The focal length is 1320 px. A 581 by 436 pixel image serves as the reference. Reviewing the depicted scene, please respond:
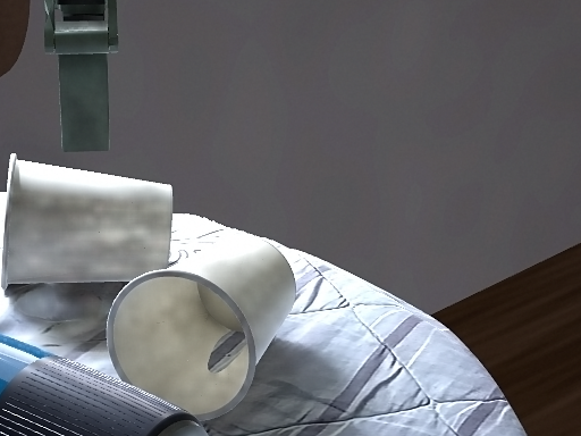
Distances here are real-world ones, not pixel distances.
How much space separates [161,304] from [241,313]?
0.252ft

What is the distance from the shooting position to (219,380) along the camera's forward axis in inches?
24.36

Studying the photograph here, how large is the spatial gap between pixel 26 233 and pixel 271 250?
0.412 ft

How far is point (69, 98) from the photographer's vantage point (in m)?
0.62

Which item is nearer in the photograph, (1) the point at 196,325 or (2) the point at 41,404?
(2) the point at 41,404

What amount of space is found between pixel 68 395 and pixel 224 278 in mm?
113

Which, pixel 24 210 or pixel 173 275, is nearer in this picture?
pixel 173 275

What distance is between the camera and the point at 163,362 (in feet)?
2.04

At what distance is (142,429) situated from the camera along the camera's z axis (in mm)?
480

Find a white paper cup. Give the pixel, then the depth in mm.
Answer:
(257, 283), 604 mm

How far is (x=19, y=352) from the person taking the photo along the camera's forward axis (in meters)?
0.52

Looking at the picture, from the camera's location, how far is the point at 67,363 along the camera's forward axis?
0.52 metres

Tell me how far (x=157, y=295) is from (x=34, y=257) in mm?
81

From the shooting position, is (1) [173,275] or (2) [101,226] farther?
(2) [101,226]

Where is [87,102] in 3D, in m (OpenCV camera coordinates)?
(-0.096, -0.055, 0.624)

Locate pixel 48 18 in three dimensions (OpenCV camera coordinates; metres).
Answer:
(-0.109, -0.090, 0.595)

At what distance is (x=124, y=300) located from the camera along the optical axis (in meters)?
0.59

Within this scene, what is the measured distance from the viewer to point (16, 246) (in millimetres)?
663
